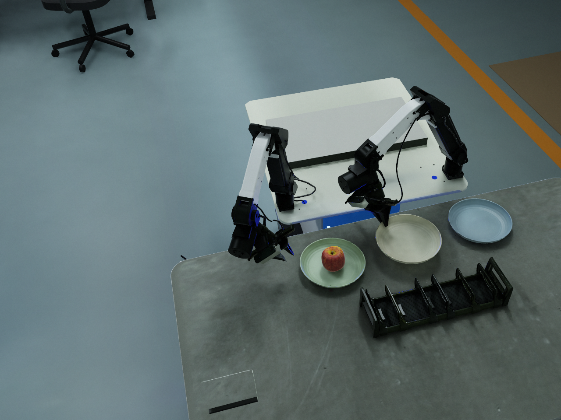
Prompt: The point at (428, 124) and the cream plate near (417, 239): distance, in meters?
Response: 0.36

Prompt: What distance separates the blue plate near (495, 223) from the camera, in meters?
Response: 1.84

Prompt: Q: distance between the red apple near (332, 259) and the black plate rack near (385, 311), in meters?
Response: 0.21

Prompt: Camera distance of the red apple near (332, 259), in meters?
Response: 1.69

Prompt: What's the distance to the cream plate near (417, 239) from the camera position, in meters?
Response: 1.78

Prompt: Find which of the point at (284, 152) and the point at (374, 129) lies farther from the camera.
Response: point at (374, 129)

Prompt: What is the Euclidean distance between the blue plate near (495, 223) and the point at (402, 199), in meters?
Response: 0.30

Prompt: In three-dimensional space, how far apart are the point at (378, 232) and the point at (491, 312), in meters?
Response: 0.40

